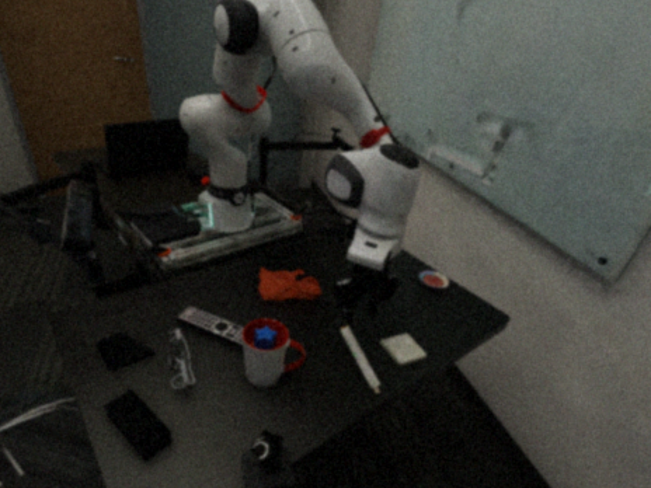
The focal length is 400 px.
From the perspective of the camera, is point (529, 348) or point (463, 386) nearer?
point (529, 348)

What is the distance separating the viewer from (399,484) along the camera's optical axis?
1457 millimetres

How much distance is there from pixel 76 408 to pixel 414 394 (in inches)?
57.81

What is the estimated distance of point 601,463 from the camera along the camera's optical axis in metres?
1.24

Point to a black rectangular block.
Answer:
(135, 425)

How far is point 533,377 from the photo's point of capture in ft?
4.82

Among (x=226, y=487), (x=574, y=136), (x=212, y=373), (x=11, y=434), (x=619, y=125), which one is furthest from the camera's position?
(x=11, y=434)

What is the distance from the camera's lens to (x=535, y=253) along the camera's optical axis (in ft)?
4.74

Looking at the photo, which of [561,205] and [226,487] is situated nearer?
[226,487]

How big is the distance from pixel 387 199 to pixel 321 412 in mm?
420

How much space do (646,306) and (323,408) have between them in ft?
3.14

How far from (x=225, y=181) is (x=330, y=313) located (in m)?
0.50

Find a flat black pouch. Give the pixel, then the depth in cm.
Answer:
(126,349), 79.4 cm

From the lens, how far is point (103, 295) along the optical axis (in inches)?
82.51

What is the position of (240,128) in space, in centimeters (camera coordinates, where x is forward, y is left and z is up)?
(112.1, 23.8, 31.8)

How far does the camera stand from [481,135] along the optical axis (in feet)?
5.33

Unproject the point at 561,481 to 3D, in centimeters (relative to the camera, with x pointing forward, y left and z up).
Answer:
(137.2, -82.9, -84.0)

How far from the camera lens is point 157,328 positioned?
0.88 metres

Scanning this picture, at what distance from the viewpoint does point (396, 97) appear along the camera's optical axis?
2228 millimetres

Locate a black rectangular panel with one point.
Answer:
(139, 159)
